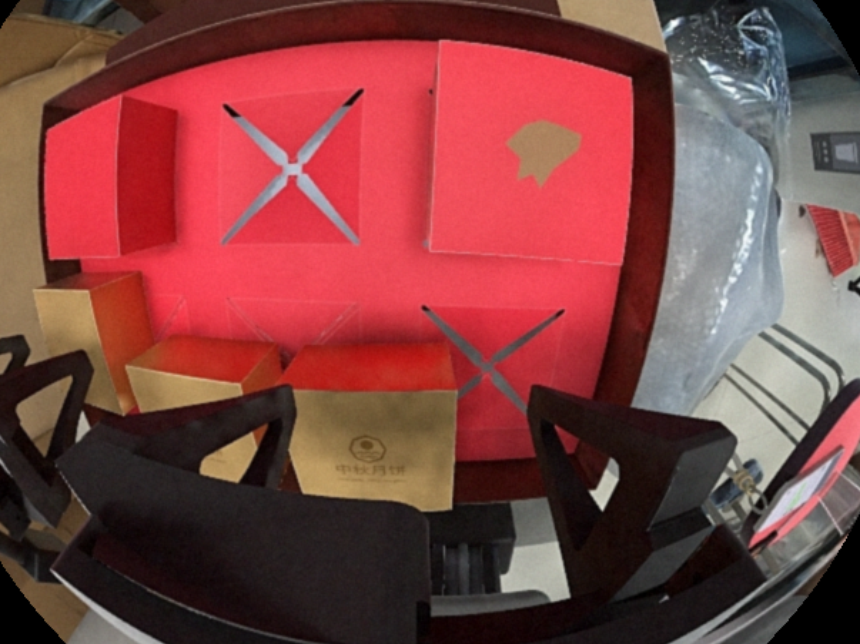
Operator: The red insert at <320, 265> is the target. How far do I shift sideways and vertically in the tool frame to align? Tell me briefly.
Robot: You'd move 4.8 centimeters to the left and 3.9 centimeters up.
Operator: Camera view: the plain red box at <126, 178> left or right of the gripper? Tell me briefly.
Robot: Left for the plain red box at <126, 178>.
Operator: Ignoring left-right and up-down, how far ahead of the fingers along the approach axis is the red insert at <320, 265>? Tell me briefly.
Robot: About 6.4 centimeters along the axis.
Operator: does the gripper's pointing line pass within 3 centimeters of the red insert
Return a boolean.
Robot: False
